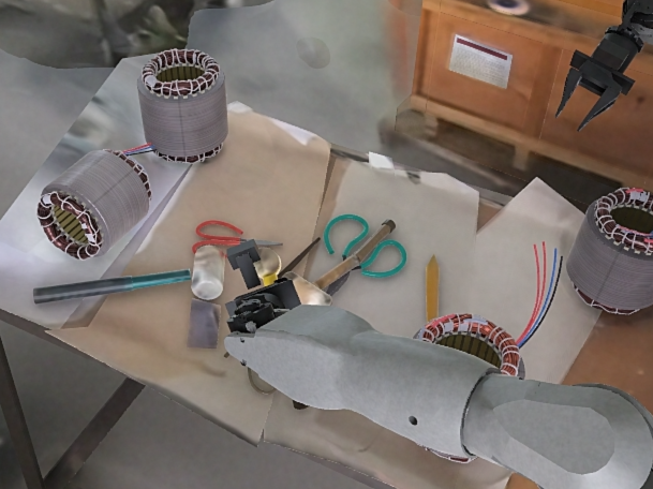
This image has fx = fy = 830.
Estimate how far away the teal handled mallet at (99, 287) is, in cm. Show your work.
True span ≈ 24.8 cm
Opposite edges: (33, 296), (190, 276)
Span in the image = √((190 - 33)² + (296 - 276)²) = 158 px
Distance = focal length · true span / span in the image = 830 · 24.8 / 158 = 130.3 cm
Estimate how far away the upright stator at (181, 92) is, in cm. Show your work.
True span ≈ 21.3 cm
Opposite edges: (178, 50), (186, 162)
Span in the image = √((186 - 178)² + (162 - 50)²) = 112 px
Distance = focal length · true span / span in the image = 830 · 21.3 / 112 = 157.8 cm
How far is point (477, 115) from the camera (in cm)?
274.6
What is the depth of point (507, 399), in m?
0.772
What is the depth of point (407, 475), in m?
1.075
